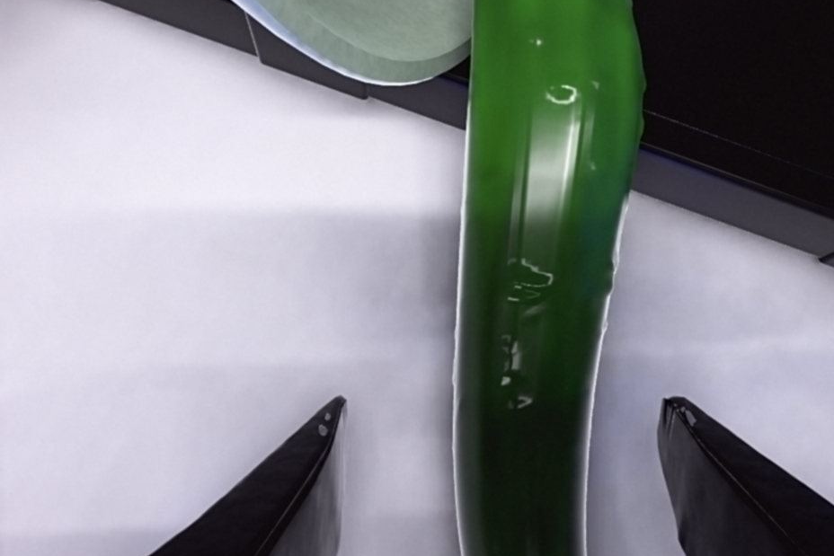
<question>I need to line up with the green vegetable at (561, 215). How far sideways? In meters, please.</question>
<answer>right: 0.009</answer>
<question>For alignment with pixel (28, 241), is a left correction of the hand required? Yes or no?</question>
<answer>Yes</answer>
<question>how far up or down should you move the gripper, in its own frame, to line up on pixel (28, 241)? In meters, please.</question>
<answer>up: 0.019</answer>
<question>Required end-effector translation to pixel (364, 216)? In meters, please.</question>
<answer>left: 0.029, up: 0.019, forward: 0.049</answer>
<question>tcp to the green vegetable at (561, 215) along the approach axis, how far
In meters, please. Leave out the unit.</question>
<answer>0.013</answer>
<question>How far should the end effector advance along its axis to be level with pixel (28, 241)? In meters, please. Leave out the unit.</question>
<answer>0.037</answer>
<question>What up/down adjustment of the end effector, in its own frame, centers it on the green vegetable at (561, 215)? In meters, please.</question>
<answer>up: 0.034</answer>
